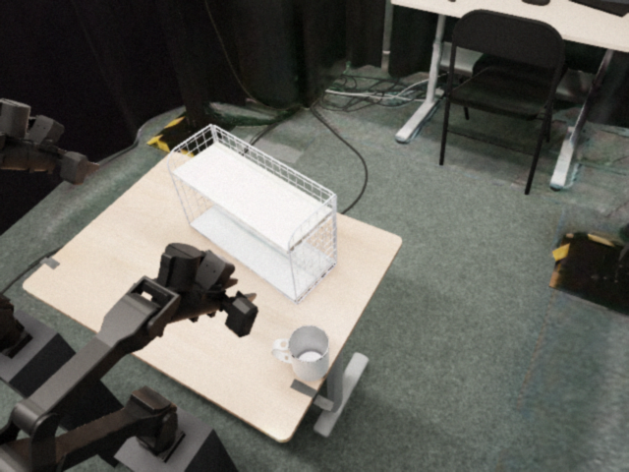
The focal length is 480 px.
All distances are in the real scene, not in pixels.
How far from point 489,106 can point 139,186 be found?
143.1 centimetres

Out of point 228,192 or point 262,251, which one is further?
point 262,251

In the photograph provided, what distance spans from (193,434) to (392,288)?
1.162 m

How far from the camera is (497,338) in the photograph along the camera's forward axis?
1811mm

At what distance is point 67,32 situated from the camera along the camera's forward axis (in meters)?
2.107

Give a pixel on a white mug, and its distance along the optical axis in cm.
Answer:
(314, 357), 106.9 cm

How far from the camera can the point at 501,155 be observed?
2473mm

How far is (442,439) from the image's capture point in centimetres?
158.6

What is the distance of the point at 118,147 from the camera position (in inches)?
102.58

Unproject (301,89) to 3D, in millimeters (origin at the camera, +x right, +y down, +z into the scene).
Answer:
(-74, -815, 2707)

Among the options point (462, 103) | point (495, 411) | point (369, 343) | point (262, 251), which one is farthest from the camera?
point (462, 103)

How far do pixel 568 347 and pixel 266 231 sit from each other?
1.332 metres

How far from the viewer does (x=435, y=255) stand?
2.078 metres

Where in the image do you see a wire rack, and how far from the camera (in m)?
(276,224), 1.061 m

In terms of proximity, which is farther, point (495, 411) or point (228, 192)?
point (495, 411)

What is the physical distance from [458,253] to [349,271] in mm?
1010

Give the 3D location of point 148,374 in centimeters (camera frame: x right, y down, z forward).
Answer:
(-60.7, 50.6, 177.6)

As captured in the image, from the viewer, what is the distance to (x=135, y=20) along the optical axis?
2.389 meters

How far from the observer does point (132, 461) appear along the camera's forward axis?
3.107ft
